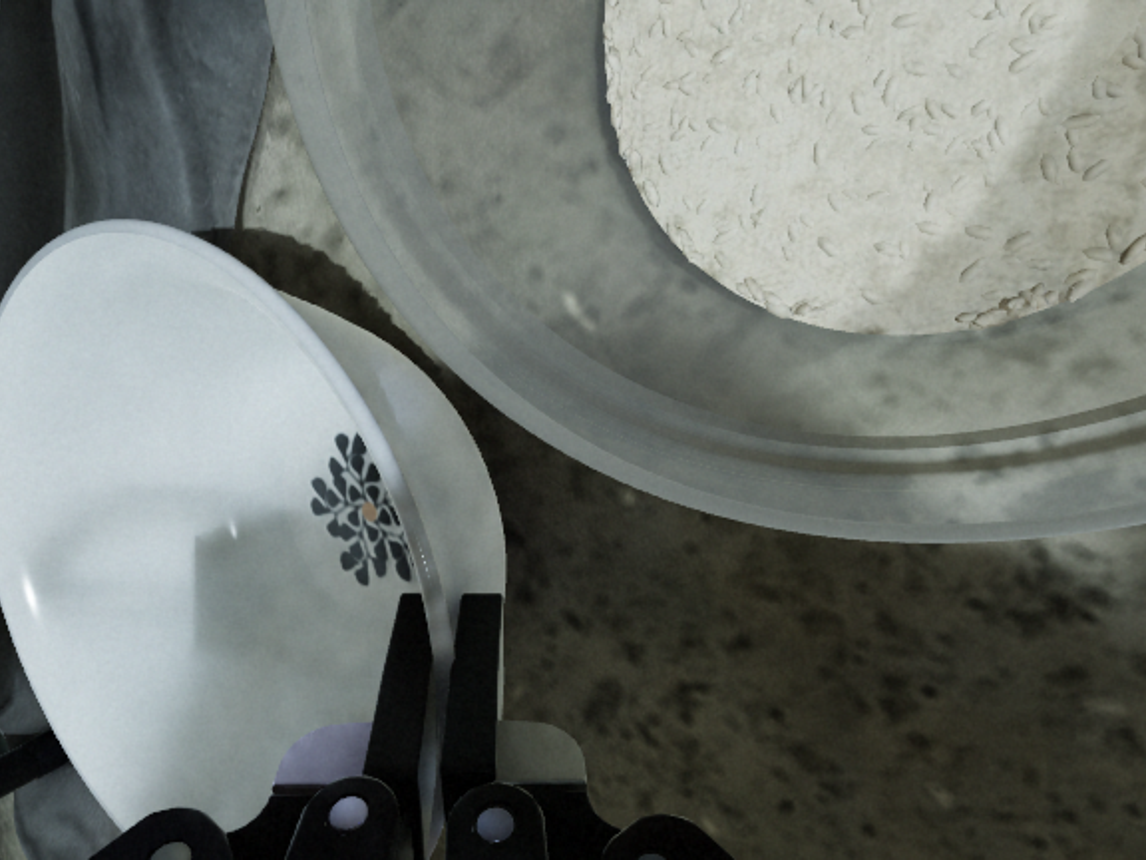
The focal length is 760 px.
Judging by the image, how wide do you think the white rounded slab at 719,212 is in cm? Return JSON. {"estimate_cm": 2.0}
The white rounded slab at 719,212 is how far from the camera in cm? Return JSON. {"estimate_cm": 13.6}
